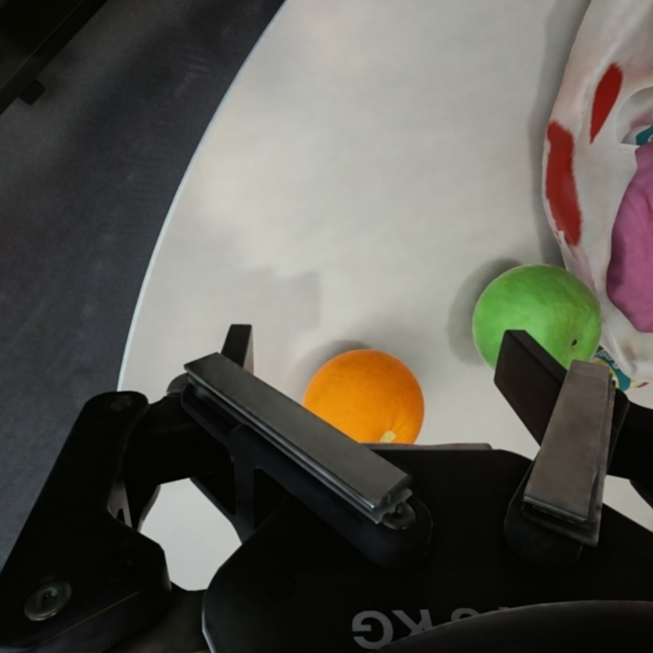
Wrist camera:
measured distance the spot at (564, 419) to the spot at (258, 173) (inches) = 7.5
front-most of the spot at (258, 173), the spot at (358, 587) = spot at (358, 587)
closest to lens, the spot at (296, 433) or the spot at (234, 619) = spot at (234, 619)
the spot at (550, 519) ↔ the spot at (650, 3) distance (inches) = 10.9
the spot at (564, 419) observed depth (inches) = 3.7
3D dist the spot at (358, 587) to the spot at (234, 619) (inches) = 0.7
